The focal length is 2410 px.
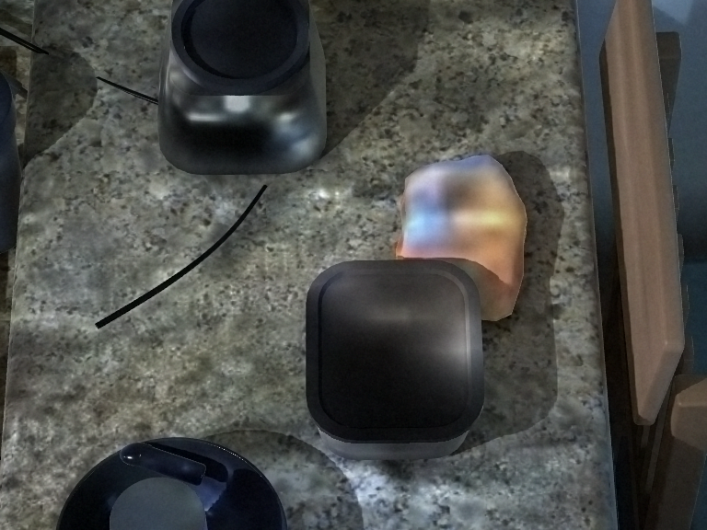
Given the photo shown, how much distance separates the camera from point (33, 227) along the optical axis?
2128mm

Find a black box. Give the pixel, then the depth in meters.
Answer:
(410, 355), 1.978 meters

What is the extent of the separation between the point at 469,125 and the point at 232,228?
0.780 ft

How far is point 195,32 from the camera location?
2.104m

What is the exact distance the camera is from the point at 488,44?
7.313 feet

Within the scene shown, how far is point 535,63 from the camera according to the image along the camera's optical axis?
7.273ft

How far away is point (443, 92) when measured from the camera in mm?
2200

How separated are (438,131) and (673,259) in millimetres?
283

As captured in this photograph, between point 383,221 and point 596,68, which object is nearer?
point 383,221

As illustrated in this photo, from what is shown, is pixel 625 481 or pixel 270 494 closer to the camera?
pixel 270 494

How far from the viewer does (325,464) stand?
1997mm

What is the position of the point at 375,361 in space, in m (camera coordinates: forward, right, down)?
(1.976, 0.018, 0.079)

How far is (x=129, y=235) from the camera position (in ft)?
6.963

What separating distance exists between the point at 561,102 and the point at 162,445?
51.6 cm

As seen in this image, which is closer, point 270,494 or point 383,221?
point 270,494

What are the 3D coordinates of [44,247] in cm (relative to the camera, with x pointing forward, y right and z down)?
(211.7, -27.1, -1.5)

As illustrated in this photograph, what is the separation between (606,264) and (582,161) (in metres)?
0.618

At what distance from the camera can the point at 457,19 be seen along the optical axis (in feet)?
7.366
